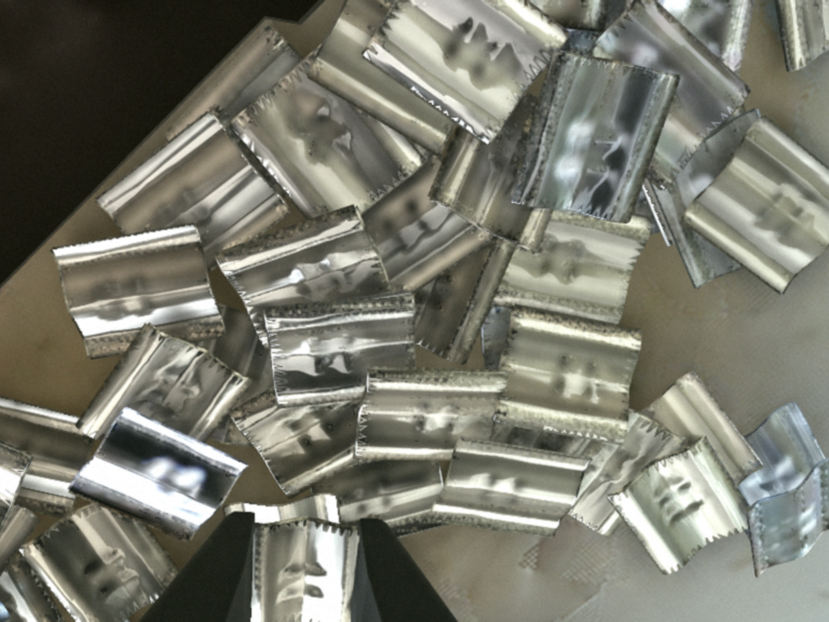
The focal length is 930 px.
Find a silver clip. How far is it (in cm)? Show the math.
Location: (757, 228)
Edges: (732, 259), (814, 155)
Size in the image = √((814 - 732)² + (259 - 155)²) = 132 px
Physical size ≈ 1.5 cm
Distance = focal length · physical size / size in the image = 930 · 1.5 / 132 = 10.6 cm
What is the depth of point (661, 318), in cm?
12.4
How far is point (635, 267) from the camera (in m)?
0.12
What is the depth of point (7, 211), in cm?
13.7
